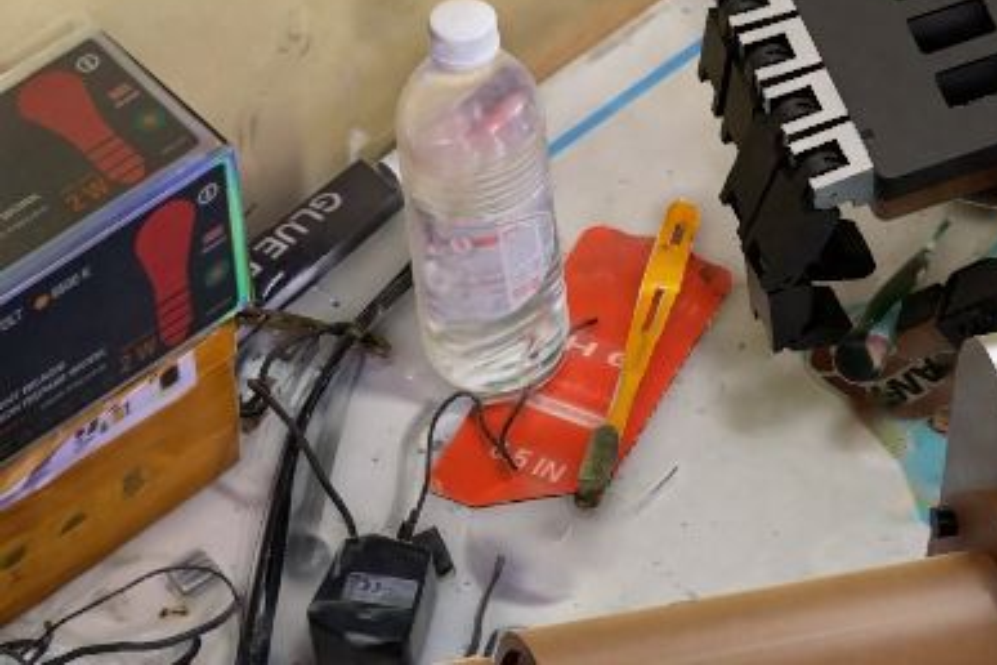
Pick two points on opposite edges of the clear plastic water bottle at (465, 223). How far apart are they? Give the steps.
True span ≈ 6.5 cm
Edge pixels: (407, 231), (556, 213)
Apparent span = √((556 − 407)² + (231 − 213)²) = 150 px
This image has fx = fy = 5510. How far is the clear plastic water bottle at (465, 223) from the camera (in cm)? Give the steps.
Depth = focal length × true span / apparent span = 5510 × 6.5 / 150 = 238.8 cm
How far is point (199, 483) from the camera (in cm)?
241.0
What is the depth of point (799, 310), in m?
2.37
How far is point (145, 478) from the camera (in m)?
2.38
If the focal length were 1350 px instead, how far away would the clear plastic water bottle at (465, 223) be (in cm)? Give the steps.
Depth = focal length × true span / apparent span = 1350 × 6.5 / 150 = 58.5 cm
